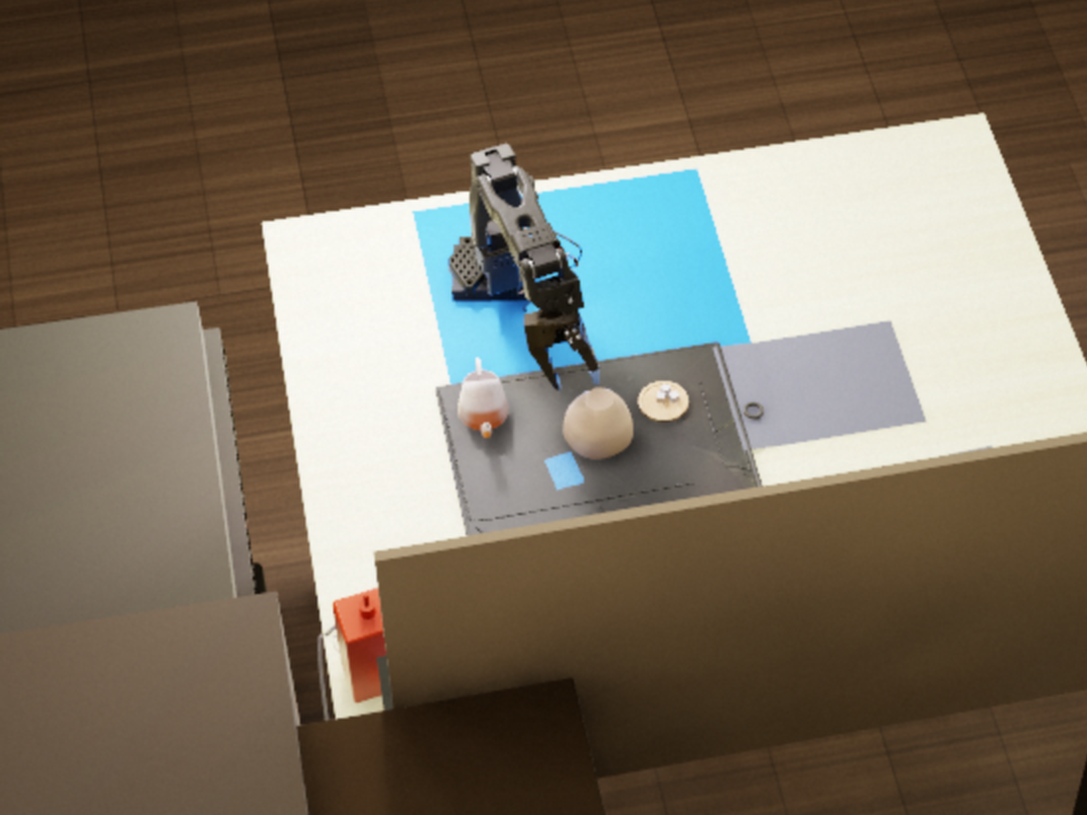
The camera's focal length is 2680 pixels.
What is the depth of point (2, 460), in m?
3.087
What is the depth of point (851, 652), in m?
2.903
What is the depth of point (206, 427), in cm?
311.8
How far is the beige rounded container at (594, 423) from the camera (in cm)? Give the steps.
Real size ≈ 8.5 cm
Edge pixels: (574, 450), (623, 401)
Size in pixels = √((623 - 574)² + (450 - 401)²) = 69 px
Depth = focal length · real size / size in pixels = 2680 · 8.5 / 69 = 330.1 cm
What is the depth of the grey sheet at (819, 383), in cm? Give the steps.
Real size ≈ 22.1 cm
Edge pixels: (736, 398), (909, 369)
Size in pixels = √((909 - 736)² + (398 - 369)²) = 175 px
Depth = focal length · real size / size in pixels = 2680 · 22.1 / 175 = 338.4 cm
